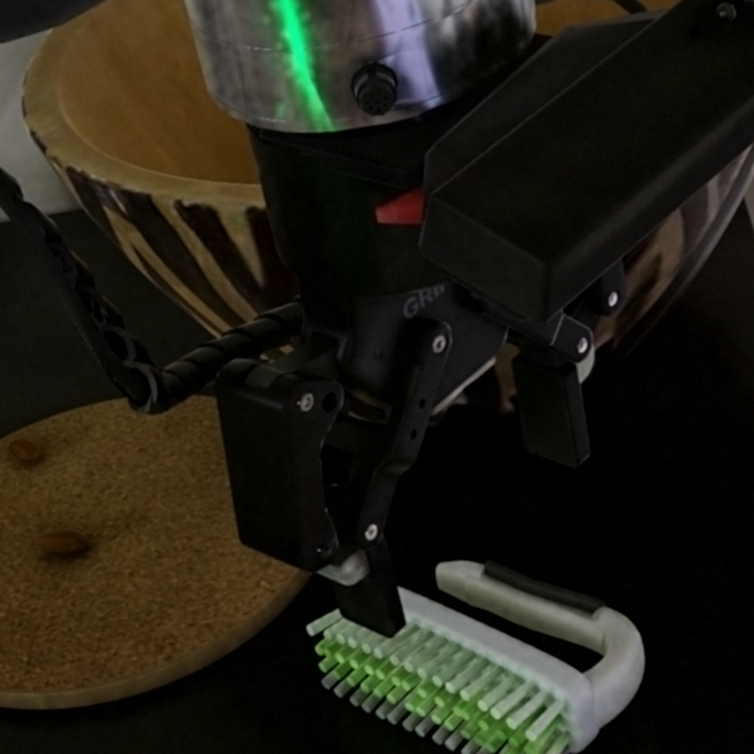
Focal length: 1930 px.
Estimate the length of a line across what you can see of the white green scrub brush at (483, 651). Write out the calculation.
Real size: about 6.6 cm
Opposite edges: (439, 744), (521, 574)
Size in the image = sqrt((521 - 439)^2 + (744 - 574)^2) = 189 px
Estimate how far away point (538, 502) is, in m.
0.725
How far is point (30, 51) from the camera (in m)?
0.957
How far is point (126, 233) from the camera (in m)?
0.703
